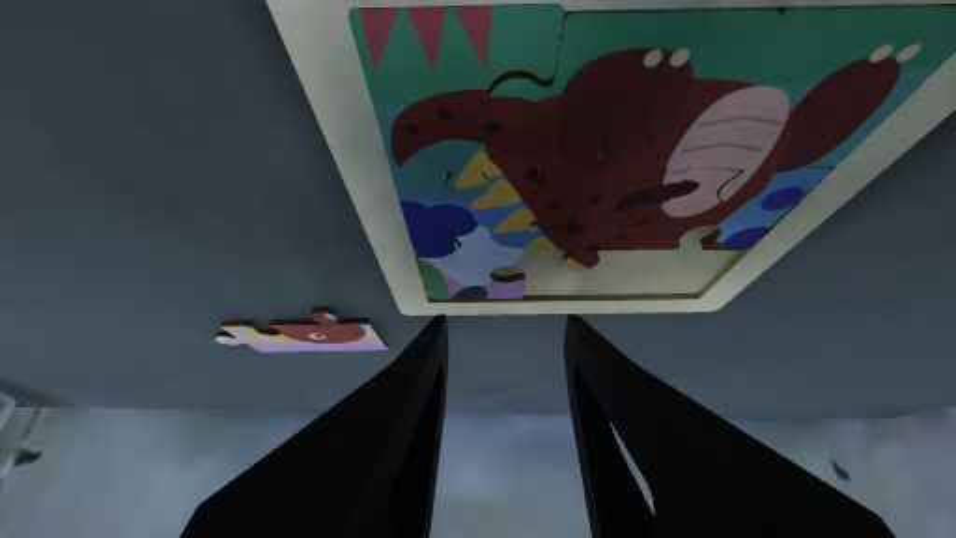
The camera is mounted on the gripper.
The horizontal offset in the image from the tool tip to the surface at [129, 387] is 8.8 inches to the left.
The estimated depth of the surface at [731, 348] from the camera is 7.3 inches.
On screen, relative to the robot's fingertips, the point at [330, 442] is lower.
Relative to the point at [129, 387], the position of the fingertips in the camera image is higher.
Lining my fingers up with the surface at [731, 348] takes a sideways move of 4.3 inches to the right.
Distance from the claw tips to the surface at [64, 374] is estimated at 10.2 inches.
